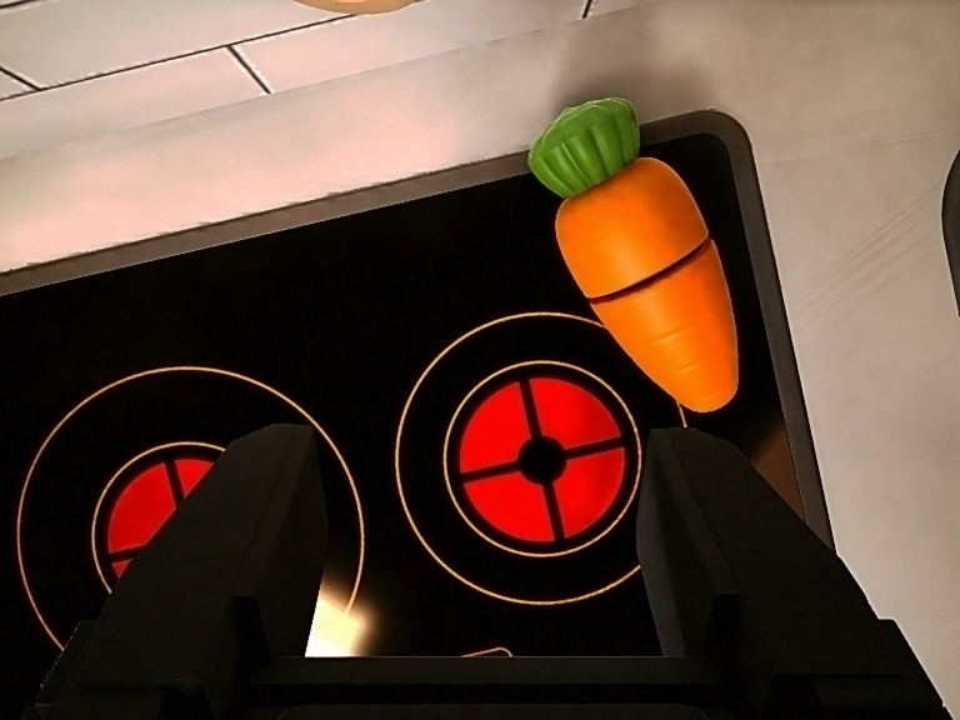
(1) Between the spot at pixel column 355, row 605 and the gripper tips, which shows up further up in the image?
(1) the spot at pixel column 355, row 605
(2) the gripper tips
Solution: 2
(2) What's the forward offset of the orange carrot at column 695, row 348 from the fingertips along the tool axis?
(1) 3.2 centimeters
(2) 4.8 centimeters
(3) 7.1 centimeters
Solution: 3
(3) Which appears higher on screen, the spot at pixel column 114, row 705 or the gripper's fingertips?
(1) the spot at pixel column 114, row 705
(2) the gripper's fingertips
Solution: 2
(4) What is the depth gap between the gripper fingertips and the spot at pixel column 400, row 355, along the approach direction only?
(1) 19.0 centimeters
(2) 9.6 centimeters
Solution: 2
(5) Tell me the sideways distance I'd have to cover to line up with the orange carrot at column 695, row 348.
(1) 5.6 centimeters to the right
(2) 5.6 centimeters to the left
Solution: 1
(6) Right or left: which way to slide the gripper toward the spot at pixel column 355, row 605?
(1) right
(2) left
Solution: 2
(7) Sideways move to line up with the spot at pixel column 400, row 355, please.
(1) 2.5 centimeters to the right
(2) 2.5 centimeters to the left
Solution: 2
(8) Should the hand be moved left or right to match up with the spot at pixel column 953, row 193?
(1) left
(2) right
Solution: 2
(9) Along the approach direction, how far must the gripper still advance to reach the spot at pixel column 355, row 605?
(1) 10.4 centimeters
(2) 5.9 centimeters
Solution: 2
